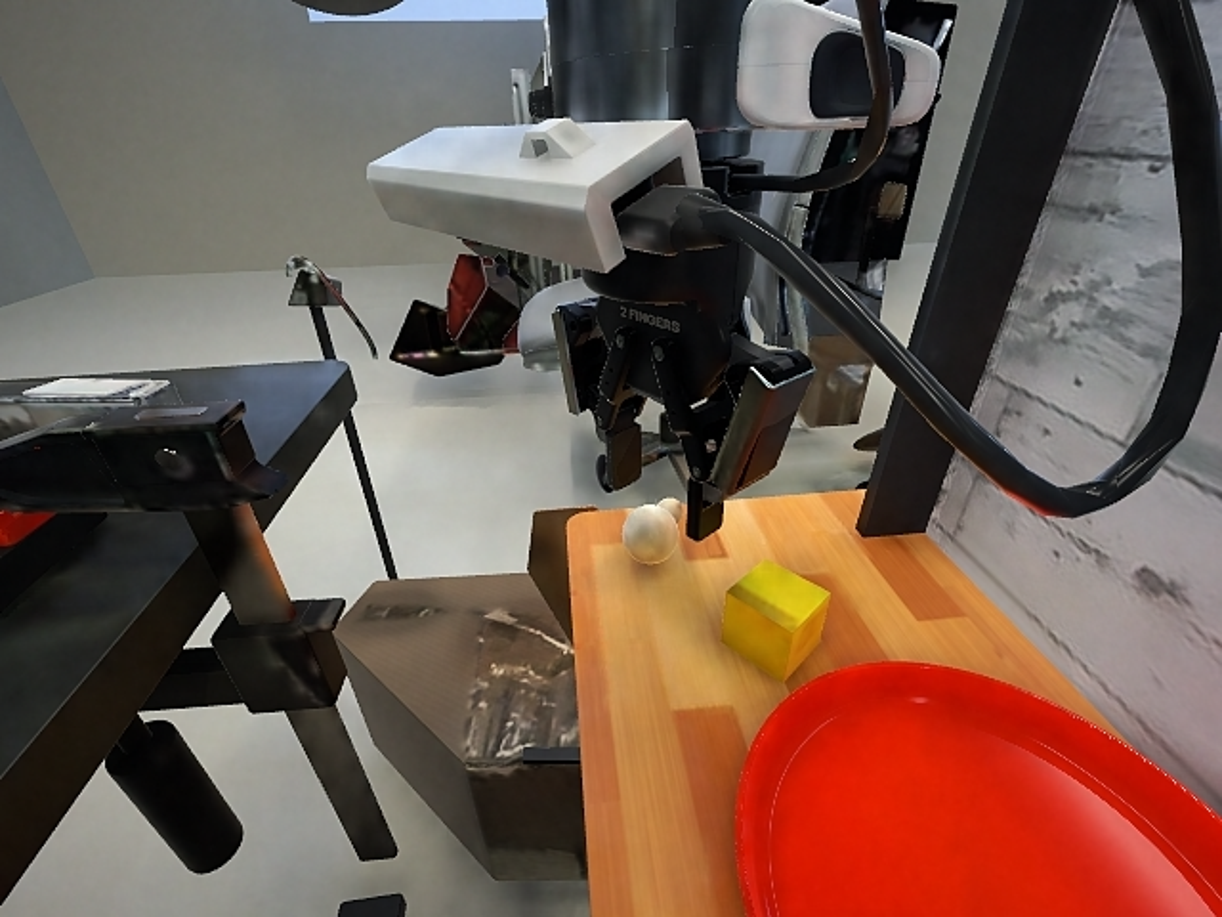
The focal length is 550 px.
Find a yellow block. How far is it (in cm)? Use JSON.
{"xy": [764, 598], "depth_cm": 28.2}
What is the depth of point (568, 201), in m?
0.122
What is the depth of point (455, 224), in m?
0.173
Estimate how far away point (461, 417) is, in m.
1.840
